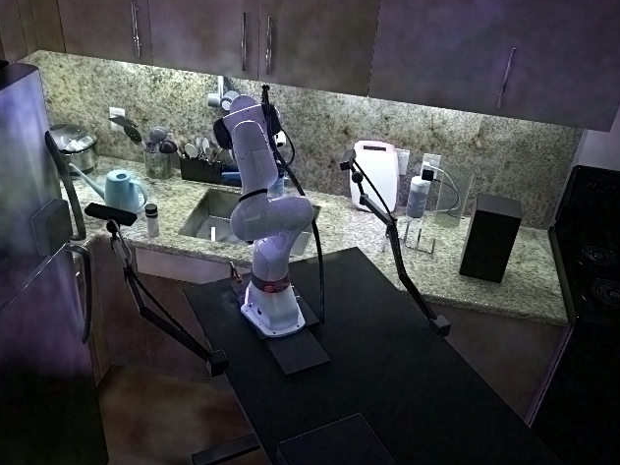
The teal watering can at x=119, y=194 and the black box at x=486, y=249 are 1.44 m apart.
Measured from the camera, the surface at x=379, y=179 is 2.57 m away.
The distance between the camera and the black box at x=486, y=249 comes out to 2.19 m.
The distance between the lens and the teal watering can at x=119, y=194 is 2.38 m.
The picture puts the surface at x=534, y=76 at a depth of 1.99 m.
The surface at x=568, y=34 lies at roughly 1.90 m from the camera.
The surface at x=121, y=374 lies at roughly 2.87 m from the camera.
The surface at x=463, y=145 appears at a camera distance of 2.48 m.
